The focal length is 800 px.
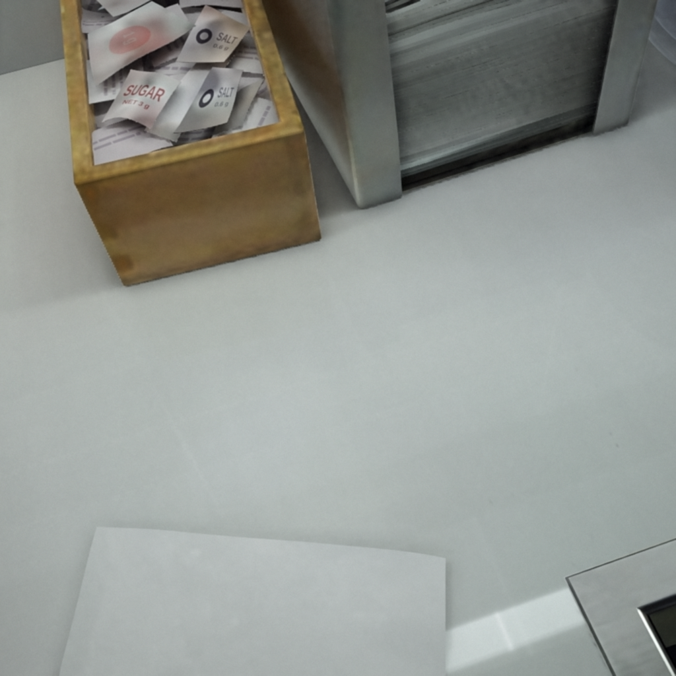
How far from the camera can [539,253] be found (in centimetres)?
33.8

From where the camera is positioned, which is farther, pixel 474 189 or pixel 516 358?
pixel 474 189

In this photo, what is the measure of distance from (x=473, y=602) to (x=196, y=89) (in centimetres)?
22.6

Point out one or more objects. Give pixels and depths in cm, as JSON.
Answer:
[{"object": "sugar packet", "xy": [139, 104], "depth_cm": 31.6}, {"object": "salt packet", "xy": [216, 109], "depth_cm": 31.2}, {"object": "white packet", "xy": [141, 31], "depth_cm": 34.7}, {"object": "metal napkin holder", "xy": [351, 121], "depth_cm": 32.0}]

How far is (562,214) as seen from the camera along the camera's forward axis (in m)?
0.350

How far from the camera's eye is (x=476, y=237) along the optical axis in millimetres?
347

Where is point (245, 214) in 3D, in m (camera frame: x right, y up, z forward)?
(-0.038, 0.051, 0.331)

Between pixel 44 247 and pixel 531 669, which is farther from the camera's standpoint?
pixel 44 247

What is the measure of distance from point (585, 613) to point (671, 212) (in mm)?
181

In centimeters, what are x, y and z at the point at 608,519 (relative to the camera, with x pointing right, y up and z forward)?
(9.1, -6.1, 26.9)

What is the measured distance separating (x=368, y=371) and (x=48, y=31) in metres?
0.276

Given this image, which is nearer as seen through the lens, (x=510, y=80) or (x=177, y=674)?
(x=177, y=674)

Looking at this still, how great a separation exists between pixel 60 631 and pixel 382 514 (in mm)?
114

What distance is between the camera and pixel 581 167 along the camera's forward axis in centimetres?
36.5

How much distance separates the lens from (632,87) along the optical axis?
359mm

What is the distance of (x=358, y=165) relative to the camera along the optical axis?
34.0 cm

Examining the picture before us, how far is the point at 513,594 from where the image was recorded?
258mm

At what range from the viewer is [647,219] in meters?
0.344
